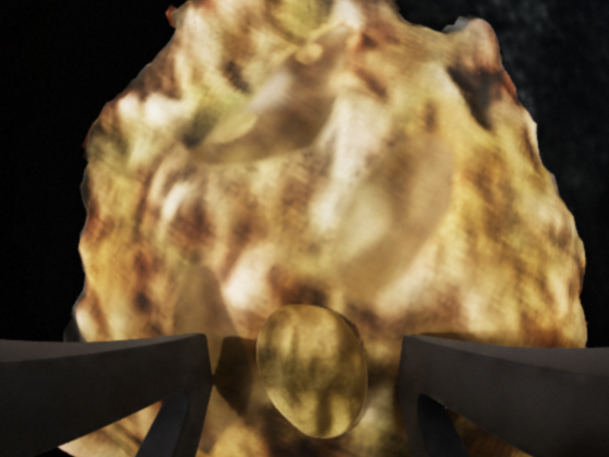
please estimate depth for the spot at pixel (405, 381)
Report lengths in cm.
6.1
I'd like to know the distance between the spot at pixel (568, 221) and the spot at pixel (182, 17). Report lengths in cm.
12.8
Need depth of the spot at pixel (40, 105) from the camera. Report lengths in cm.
6.8
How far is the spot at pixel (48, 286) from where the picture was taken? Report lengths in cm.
7.5
